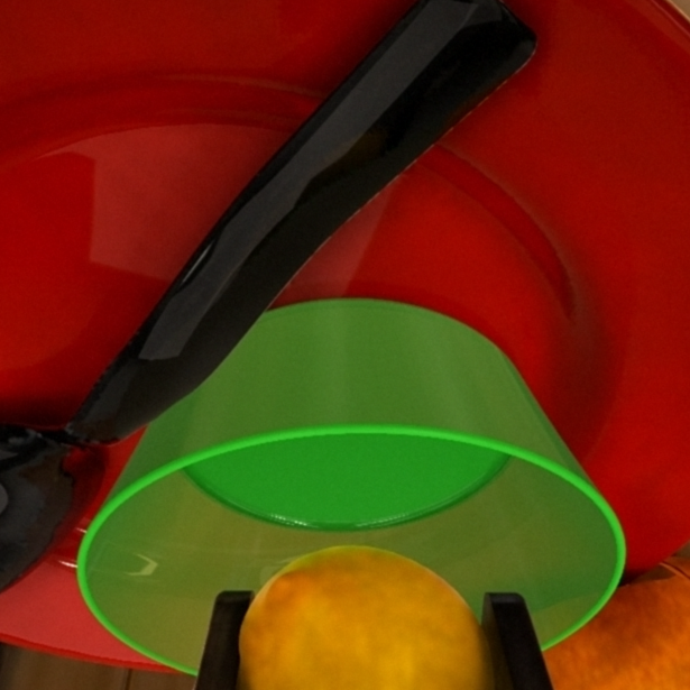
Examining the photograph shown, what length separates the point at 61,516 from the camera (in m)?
0.208

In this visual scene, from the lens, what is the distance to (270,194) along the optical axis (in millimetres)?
124

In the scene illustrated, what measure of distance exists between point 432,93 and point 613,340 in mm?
81

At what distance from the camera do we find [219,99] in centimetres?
13.1

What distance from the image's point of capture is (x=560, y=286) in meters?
0.162

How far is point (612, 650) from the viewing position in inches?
7.95

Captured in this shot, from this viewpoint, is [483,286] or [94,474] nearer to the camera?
[483,286]

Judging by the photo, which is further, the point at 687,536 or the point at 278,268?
the point at 687,536

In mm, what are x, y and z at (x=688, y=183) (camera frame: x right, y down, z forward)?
(59, -28, 127)

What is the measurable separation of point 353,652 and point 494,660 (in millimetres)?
30

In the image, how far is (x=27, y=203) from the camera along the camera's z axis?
0.150 metres

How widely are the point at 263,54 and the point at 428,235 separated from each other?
0.056 m

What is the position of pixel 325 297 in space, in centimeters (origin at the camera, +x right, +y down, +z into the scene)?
(-0.4, -1.1, 16.8)

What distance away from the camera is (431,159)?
0.141 metres

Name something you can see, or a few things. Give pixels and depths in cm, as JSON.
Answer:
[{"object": "black spoon", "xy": [342, 140], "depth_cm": 11.6}]

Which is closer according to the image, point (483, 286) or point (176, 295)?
point (176, 295)

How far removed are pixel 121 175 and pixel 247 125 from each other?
2.8 centimetres

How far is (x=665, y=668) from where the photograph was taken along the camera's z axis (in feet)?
0.645
